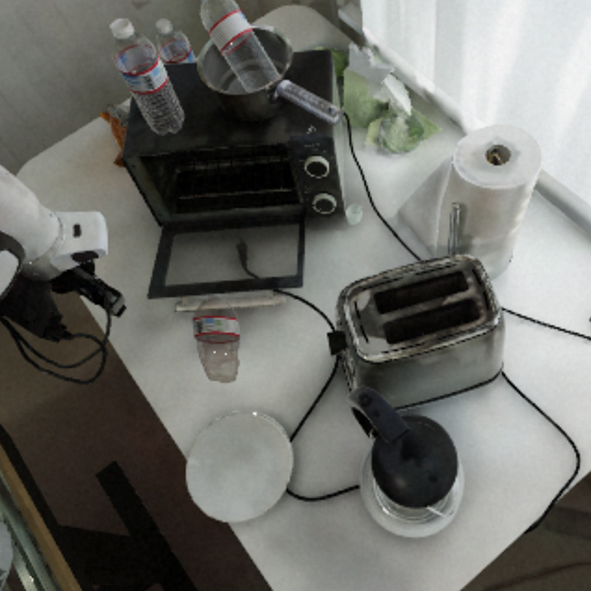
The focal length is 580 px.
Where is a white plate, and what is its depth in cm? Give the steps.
Position in the image: (229, 482)
Endpoints: (238, 414), (238, 522)
Size in pixels = 522 - 414 = 108 px
Actual size: about 16.9 cm
Depth = focal length * actual size / size in pixels = 580 * 16.9 / 108 = 90.8 cm
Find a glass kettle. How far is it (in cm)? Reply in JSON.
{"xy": [409, 482], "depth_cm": 69.0}
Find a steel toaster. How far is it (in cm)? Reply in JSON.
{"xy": [432, 315], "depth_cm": 84.1}
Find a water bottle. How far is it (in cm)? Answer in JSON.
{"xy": [227, 21], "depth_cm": 88.6}
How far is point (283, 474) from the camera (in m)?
0.908
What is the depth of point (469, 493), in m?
0.886
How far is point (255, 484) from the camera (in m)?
0.914
